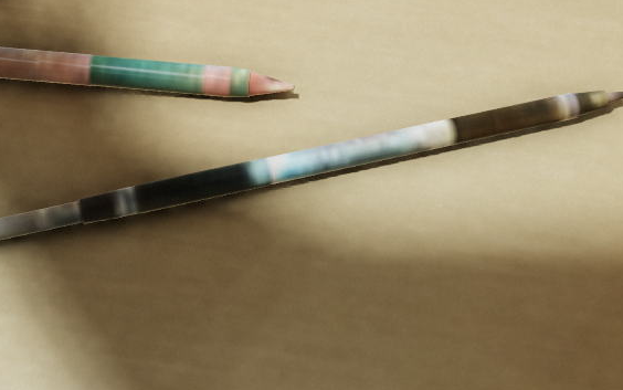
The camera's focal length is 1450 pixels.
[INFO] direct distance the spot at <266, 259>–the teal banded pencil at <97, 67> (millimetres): 80
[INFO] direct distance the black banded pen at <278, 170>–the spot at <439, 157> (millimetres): 49
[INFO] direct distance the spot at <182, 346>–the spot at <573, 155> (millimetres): 130
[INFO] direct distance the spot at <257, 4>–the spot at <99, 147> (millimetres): 73
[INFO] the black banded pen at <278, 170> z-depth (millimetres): 413
